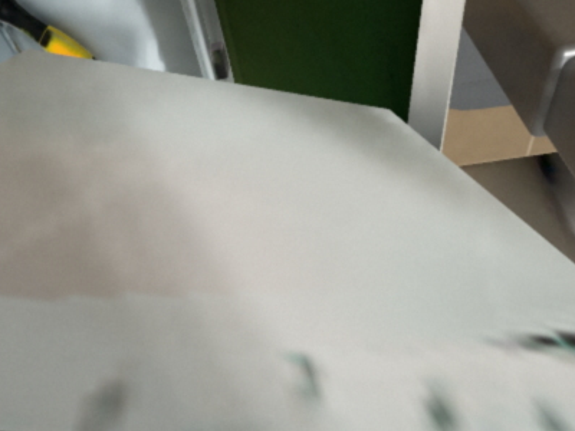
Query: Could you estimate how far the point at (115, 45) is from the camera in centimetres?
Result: roughly 28.5 cm
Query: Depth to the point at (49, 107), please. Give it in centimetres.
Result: roughly 6.3 cm
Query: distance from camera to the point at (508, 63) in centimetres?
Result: roughly 68.3 cm
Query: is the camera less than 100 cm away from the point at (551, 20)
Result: yes
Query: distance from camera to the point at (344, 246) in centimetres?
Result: roughly 4.9 cm
